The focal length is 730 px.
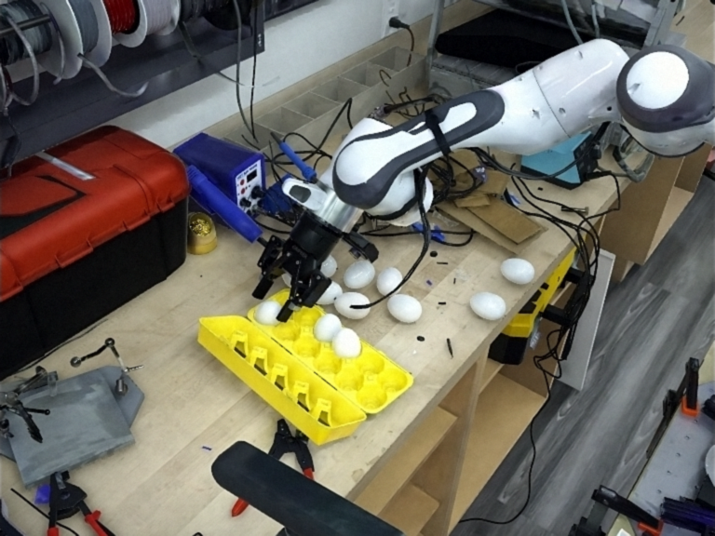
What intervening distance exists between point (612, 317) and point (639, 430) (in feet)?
1.691

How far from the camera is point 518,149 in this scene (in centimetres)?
100.7

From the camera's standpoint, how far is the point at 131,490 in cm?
98.8

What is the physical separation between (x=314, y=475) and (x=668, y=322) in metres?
2.046

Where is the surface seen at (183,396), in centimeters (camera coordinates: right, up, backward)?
(-26.5, -19.7, -111.7)

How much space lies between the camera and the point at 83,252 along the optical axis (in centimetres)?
112.4

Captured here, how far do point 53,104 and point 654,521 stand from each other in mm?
1118

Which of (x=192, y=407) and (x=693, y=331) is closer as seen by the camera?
(x=192, y=407)

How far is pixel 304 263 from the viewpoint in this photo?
1.169 m

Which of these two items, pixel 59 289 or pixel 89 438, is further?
pixel 59 289

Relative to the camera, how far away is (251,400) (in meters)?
1.117

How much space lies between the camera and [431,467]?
5.441 feet

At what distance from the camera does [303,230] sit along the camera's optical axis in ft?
3.786

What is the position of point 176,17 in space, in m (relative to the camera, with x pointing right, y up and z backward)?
(-0.297, 0.412, -1.202)

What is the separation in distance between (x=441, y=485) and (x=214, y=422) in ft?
2.495

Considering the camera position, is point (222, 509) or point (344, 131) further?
point (344, 131)

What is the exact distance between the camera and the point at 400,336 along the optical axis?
123.8cm
